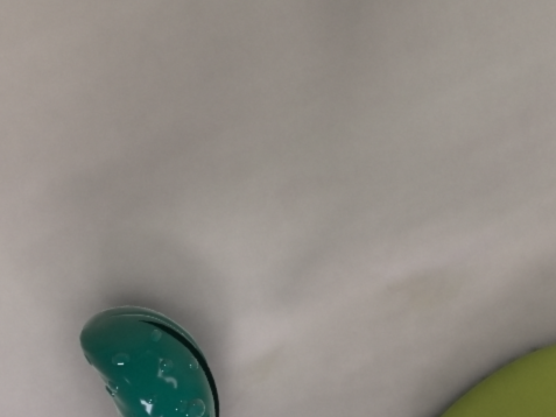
<question>How far is the point at [281, 393] from me, looking through this camera? I need it in centimetres. Just the number.</question>
<answer>14.8</answer>
<question>Which of these is closer to the viewer: the point at [520, 395] or the point at [254, 84]?</question>
<answer>point at [254, 84]</answer>
<question>What's the distance to the point at [322, 177] from the camera position? I need it in centimetres. Just the number.</question>
<answer>13.2</answer>
<question>Estimate how far from the lens the green cucumber at [168, 362] is. I need it in centimetres. Just the number.</question>
<answer>11.3</answer>
